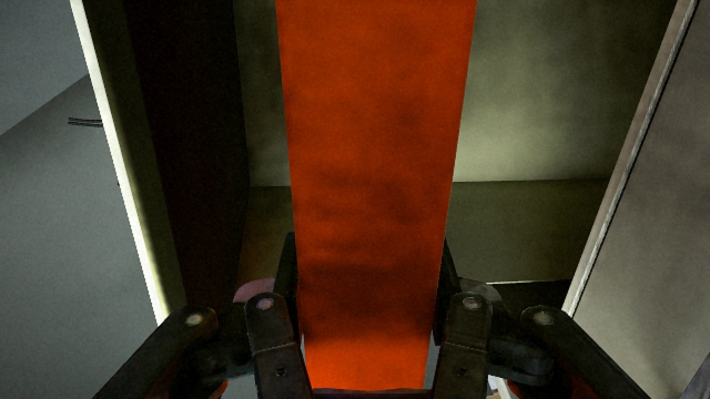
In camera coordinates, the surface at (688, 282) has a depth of 0.173m.
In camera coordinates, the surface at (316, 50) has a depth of 0.101m.
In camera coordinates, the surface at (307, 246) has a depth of 0.132m.
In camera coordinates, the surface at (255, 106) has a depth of 0.481m.
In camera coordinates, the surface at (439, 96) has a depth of 0.107m.
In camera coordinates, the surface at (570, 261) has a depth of 0.439m.
